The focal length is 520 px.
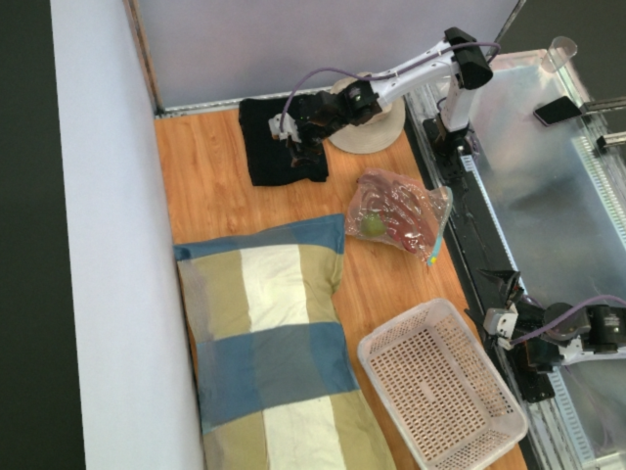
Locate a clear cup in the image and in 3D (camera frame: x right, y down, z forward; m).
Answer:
(557, 57), at (0.751, -0.547, 1.606)

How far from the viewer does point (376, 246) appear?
4.506 ft

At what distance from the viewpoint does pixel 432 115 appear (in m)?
1.562

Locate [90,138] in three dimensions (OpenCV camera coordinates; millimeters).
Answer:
(-205, -89, 472)

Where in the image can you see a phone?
(553, 117)

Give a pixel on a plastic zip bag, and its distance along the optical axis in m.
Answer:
(380, 201), 1.315 m

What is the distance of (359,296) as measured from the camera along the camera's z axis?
1.314 meters

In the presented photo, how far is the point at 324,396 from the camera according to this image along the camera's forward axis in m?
1.057

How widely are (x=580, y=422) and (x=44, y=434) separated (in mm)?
1681

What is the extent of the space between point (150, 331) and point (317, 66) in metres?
1.096

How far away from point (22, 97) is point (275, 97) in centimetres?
139.3

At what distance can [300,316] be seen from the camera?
1.139 m

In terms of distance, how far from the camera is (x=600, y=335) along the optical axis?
3.064 ft

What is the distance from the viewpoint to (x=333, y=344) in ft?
3.769

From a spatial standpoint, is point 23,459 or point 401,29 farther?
point 23,459

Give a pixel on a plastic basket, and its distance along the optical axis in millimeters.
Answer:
(505, 425), 1180 millimeters

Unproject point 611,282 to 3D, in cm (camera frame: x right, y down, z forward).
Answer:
(80.6, 12.8, 140.9)

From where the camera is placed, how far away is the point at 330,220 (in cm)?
131.7

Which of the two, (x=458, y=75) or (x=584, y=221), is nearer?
(x=458, y=75)

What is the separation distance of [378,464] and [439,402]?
0.244 metres

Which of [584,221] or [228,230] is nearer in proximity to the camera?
[228,230]
